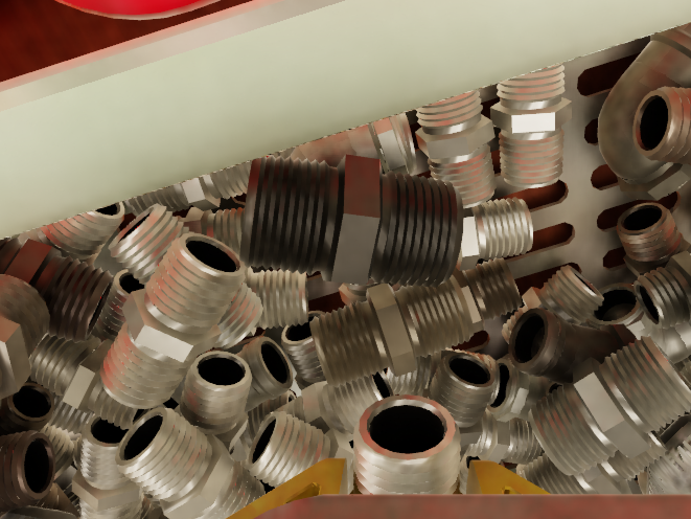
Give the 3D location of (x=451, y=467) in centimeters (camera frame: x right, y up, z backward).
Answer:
(1.9, -3.6, -10.3)

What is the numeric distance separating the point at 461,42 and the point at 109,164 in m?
0.04

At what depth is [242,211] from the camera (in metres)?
0.18

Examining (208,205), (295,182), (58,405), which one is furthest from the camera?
(58,405)

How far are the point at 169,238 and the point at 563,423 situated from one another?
0.12 m

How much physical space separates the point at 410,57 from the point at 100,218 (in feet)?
0.45

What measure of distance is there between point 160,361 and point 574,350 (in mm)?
118

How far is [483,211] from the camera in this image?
18.1cm

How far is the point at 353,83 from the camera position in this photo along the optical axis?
0.06 meters

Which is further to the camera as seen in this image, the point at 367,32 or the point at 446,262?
the point at 446,262

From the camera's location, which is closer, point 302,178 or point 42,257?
point 302,178

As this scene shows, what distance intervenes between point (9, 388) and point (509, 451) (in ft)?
0.55

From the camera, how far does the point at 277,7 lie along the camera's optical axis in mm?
60

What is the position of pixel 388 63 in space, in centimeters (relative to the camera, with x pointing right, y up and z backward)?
(0.5, 2.2, -6.3)

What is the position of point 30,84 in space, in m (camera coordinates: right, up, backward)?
(-0.033, 0.019, -0.063)

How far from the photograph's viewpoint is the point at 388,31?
0.200 ft

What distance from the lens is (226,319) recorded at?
165 millimetres

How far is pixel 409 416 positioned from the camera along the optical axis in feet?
0.38

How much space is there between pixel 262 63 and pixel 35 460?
0.17 meters

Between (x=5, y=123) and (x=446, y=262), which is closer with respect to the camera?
(x=5, y=123)

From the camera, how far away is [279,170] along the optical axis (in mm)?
121

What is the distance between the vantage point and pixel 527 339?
19.1 centimetres

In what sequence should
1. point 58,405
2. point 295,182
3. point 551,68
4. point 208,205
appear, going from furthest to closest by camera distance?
point 58,405
point 208,205
point 551,68
point 295,182
